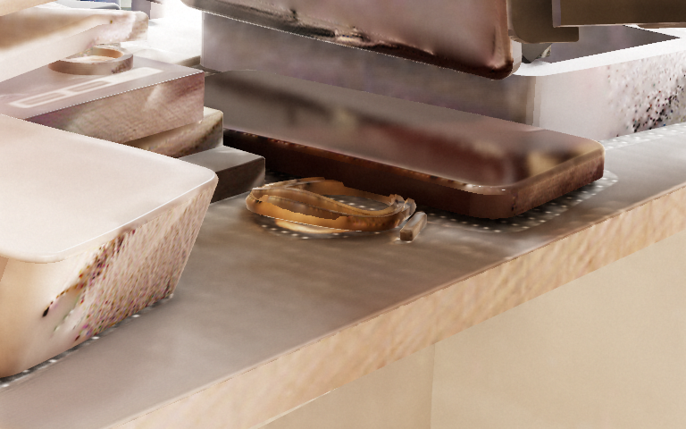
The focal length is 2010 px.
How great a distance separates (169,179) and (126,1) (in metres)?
0.411

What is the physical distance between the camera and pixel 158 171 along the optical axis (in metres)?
0.543

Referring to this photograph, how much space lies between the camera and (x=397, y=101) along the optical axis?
71.8cm

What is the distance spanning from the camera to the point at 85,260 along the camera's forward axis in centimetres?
48.9

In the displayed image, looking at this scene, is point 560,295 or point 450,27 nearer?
point 450,27

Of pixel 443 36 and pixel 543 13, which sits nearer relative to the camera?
pixel 543 13

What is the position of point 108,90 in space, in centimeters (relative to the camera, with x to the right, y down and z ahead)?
(-7.2, -3.8, 61.9)

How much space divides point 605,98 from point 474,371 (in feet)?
3.587

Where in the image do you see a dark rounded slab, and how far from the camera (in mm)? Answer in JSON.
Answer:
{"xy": [444, 175], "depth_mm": 630}

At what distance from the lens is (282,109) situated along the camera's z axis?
0.700m

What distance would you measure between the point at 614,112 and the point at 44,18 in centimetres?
21.9

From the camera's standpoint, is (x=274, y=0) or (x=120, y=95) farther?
(x=274, y=0)

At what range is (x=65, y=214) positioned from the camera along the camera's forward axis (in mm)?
505

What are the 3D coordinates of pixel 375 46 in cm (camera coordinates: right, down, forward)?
(1.2, -6.1, 73.3)

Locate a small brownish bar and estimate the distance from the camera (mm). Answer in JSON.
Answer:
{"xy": [416, 225], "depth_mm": 612}

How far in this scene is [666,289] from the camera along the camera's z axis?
1674mm

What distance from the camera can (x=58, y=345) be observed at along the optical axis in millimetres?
499

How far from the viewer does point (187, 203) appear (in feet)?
1.735

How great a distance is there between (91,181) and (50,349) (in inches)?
2.14
